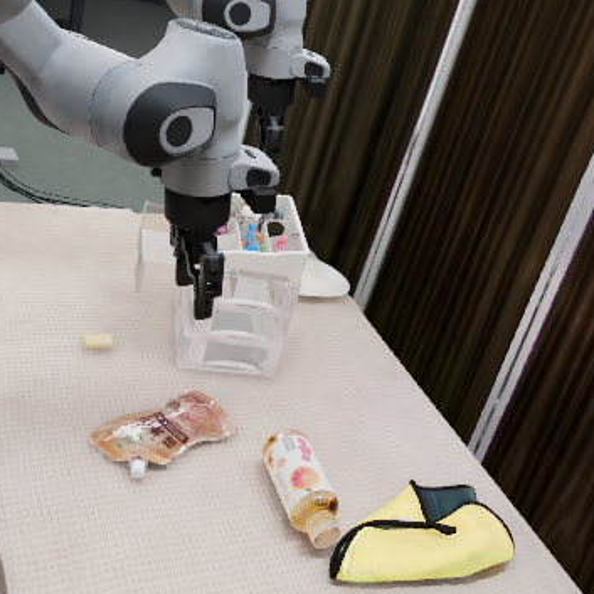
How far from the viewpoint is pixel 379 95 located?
1838 mm

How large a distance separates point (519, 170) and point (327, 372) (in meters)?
0.632

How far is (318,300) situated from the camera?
1593 millimetres

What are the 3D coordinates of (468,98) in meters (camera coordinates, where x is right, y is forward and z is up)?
(0.388, 1.708, 0.449)

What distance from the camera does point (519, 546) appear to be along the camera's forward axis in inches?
43.96

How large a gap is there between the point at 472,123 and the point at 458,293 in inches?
15.78

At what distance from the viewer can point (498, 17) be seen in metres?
1.617

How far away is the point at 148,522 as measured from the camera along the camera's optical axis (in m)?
1.010

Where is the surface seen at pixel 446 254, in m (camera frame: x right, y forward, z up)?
(0.362, 1.832, 0.102)

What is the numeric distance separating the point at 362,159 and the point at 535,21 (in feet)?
1.800

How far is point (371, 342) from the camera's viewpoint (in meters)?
1.506

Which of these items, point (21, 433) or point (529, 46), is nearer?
point (21, 433)

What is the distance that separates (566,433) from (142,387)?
36.35 inches

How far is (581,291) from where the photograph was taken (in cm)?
153.2

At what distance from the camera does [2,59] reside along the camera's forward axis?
76.1cm
